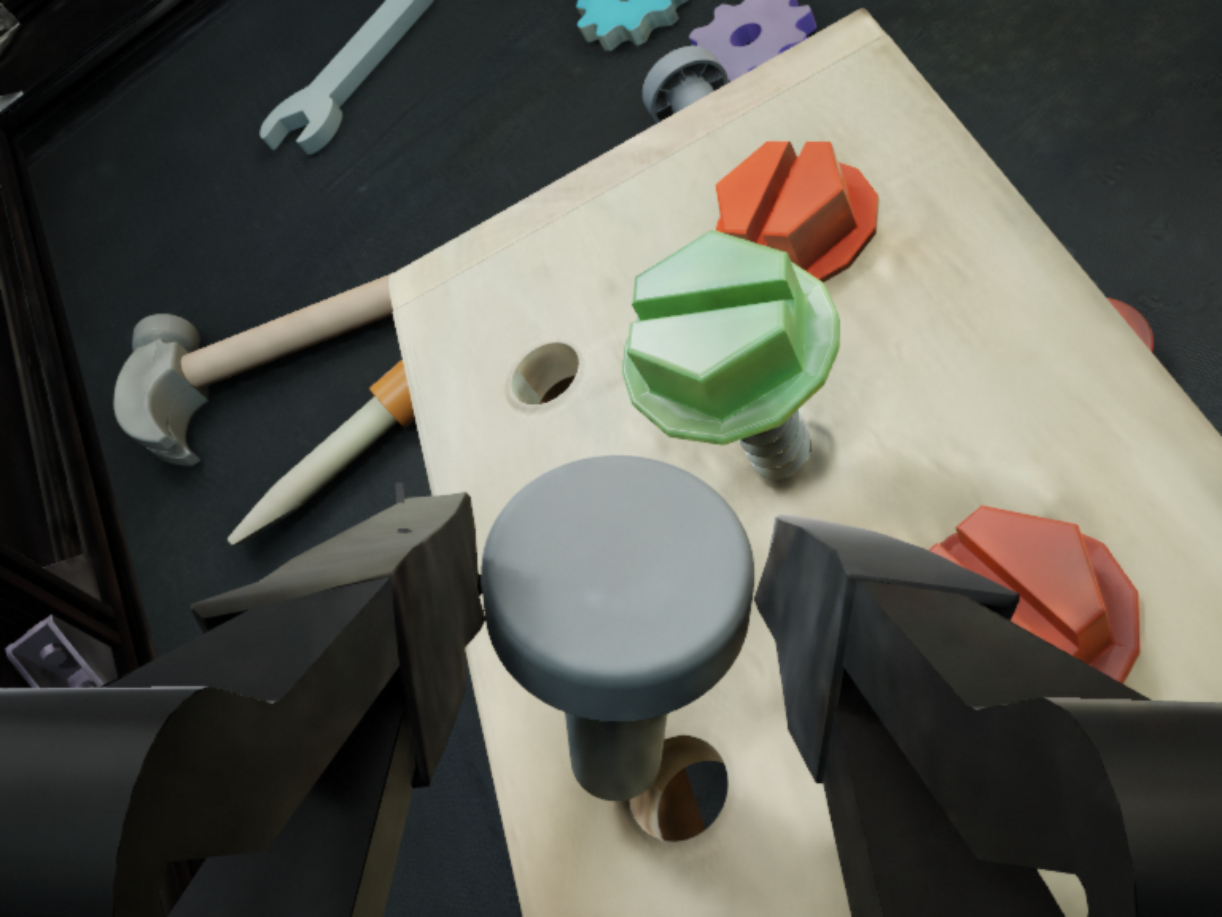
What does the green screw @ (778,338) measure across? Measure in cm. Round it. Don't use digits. three centimetres
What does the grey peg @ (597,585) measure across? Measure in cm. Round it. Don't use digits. three centimetres
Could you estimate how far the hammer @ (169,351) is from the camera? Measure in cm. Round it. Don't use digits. forty-nine centimetres
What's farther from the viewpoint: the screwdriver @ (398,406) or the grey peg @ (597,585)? the screwdriver
